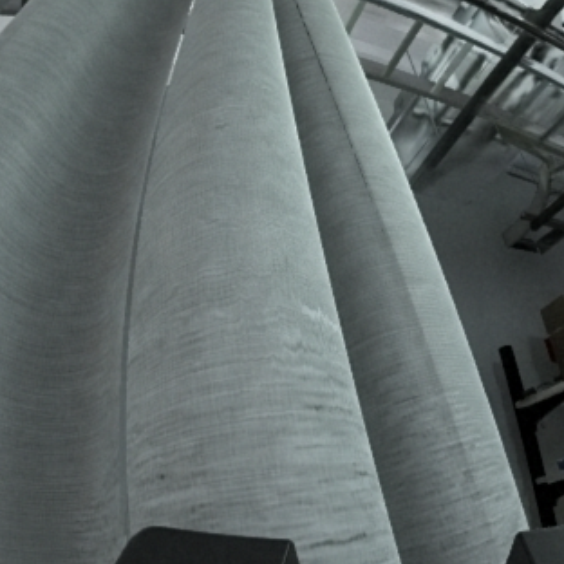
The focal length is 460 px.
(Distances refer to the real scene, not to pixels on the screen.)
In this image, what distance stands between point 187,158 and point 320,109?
0.142 m

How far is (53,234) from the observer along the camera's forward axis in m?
0.256

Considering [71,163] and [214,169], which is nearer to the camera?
[214,169]

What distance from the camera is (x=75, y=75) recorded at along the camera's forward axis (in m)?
0.310

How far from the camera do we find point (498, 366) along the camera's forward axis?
1.834m

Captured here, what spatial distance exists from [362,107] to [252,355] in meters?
0.231

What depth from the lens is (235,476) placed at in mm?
109

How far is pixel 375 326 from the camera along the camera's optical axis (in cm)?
21.0

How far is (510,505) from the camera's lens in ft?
0.549

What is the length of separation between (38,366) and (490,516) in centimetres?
22.2

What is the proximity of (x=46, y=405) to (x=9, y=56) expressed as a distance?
0.231 m

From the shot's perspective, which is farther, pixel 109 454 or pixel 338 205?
pixel 338 205

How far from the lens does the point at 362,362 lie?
0.208 meters

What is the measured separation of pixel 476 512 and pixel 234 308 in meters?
0.127

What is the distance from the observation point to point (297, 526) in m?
0.102

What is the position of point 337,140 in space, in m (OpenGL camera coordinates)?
(0.032, 0.089, -0.276)

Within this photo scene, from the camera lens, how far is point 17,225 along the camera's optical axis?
232mm

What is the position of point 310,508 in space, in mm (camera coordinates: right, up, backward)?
(5, -56, -105)

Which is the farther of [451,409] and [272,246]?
[451,409]

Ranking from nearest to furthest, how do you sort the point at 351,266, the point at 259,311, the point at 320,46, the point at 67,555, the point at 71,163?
the point at 259,311, the point at 67,555, the point at 351,266, the point at 71,163, the point at 320,46

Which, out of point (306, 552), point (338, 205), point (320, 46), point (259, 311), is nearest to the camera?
point (306, 552)

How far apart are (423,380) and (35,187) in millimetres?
245

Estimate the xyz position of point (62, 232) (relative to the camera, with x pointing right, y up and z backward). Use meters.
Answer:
(-0.136, 0.030, -0.261)
